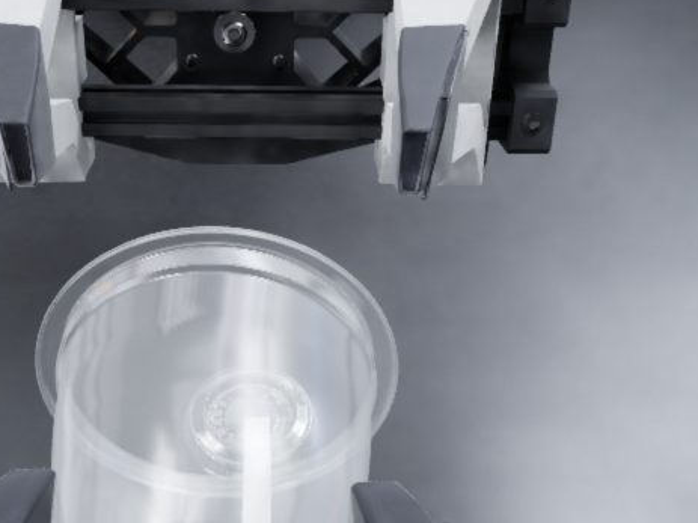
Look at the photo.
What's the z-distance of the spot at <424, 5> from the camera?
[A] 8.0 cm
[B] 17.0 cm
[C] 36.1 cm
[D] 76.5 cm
B
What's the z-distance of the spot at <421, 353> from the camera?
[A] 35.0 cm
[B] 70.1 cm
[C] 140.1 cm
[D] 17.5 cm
A
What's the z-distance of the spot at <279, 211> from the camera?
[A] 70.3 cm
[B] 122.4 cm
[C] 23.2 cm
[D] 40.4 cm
D
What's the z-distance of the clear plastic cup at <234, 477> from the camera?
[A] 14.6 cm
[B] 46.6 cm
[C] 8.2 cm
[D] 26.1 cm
C
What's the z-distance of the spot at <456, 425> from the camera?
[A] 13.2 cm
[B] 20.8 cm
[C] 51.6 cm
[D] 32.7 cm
D
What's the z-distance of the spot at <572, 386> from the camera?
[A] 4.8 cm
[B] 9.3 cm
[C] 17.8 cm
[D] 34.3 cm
D
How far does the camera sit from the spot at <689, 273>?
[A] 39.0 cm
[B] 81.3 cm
A
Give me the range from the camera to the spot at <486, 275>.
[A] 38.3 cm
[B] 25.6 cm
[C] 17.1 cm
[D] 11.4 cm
A
